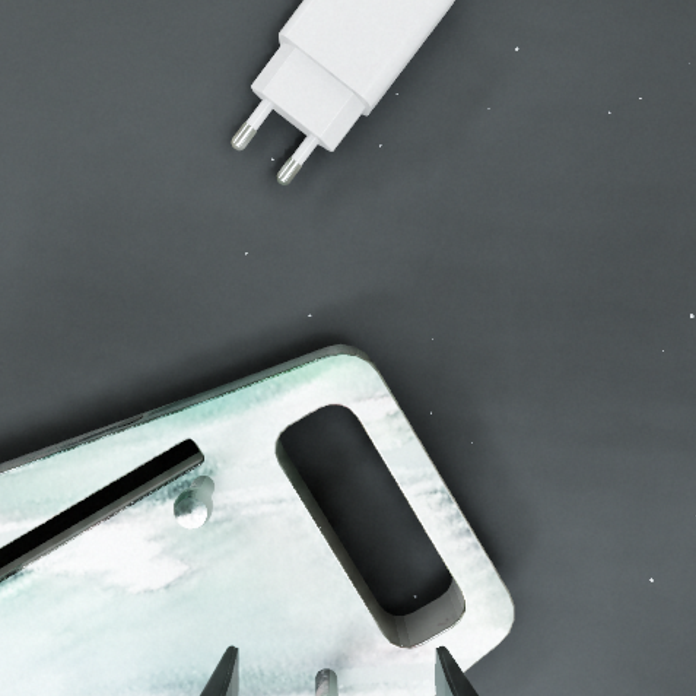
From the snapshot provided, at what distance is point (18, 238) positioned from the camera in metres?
0.230

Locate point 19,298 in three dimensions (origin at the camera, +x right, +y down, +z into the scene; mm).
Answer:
(-118, -19, 233)

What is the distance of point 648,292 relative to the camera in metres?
0.245

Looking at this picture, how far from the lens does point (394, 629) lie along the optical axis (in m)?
0.246

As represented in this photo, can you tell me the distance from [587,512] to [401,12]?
188 millimetres

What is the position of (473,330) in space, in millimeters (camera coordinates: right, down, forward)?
(45, -8, 244)

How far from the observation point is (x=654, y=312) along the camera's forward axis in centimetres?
24.6

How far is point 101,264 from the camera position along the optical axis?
0.233 meters

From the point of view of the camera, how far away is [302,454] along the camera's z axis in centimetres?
24.7

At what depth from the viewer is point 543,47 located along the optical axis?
0.756 ft

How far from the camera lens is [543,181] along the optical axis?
237 millimetres

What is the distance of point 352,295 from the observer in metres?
0.239

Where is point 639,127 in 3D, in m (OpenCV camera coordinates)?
(0.103, -0.079, 0.236)
